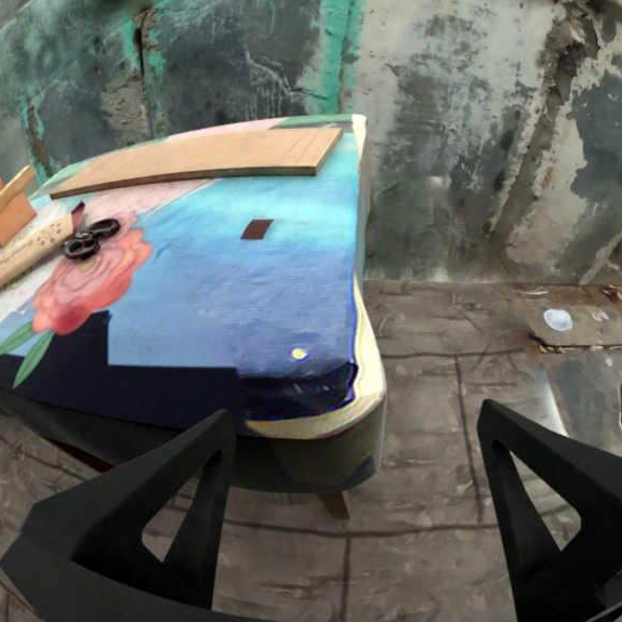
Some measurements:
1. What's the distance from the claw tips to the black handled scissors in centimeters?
43.9
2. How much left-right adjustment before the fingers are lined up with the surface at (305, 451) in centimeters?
left: 3.1
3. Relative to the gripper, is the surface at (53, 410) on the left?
yes
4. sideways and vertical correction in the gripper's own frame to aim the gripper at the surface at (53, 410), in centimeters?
left: 25.2 and down: 7.1
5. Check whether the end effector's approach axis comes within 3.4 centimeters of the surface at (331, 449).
no
